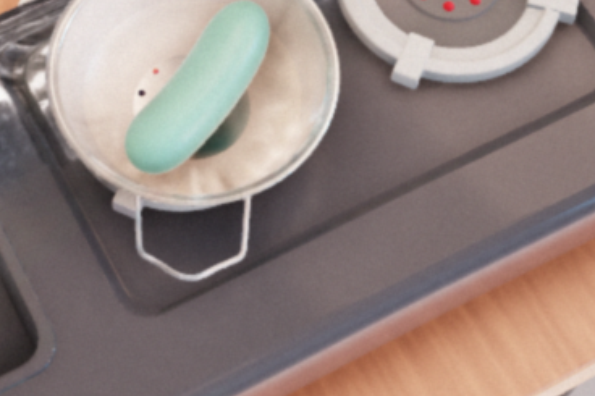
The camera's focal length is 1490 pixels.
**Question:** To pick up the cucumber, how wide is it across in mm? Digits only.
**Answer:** 23

